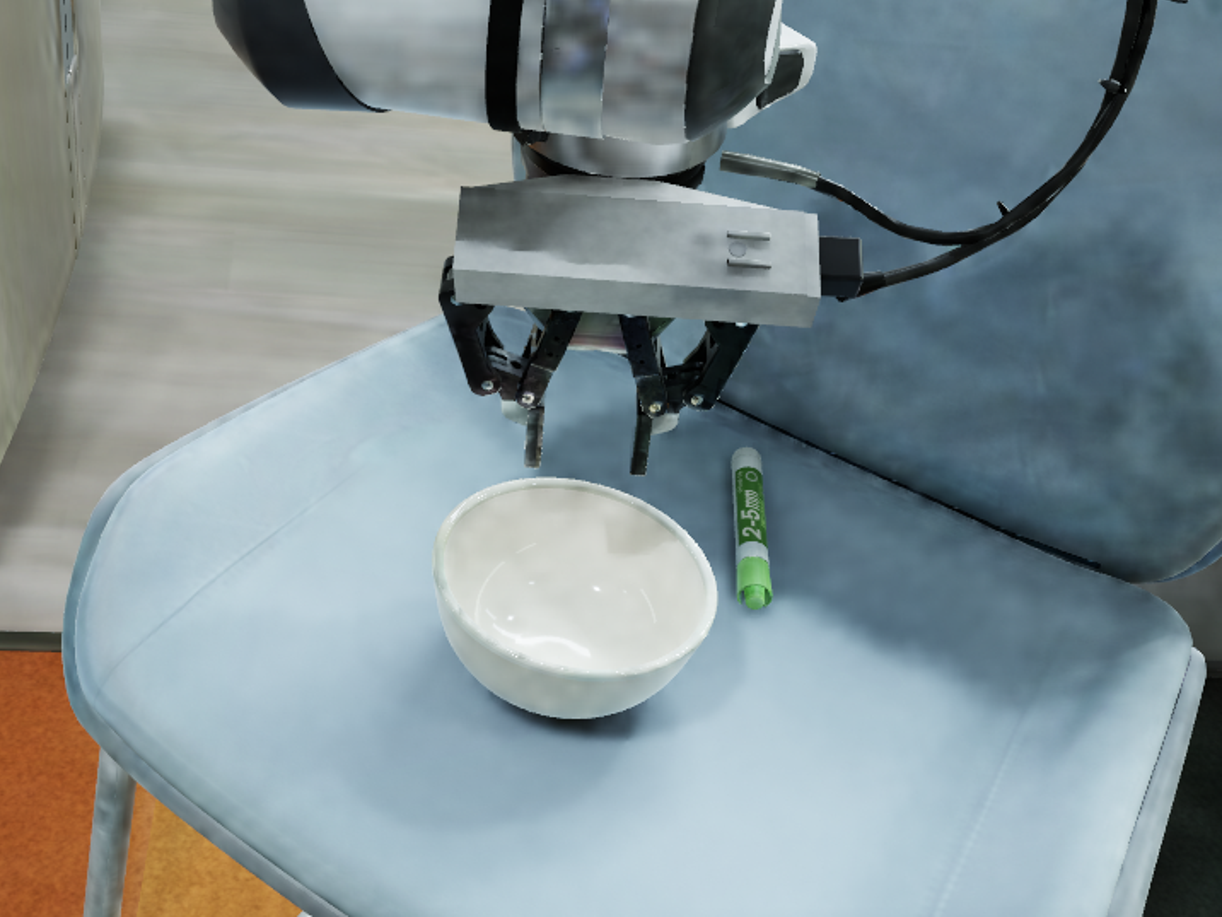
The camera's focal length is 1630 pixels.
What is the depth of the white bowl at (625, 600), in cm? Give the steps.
Real size ≈ 12.8 cm
Edges: (437, 598), (716, 598)
Size in pixels = 716 − 437 = 279 px
Depth = focal length × real size / size in pixels = 1630 × 12.8 / 279 = 74.8 cm
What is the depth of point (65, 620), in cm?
74.7
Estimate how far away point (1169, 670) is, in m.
0.795
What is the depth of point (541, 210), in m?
0.592
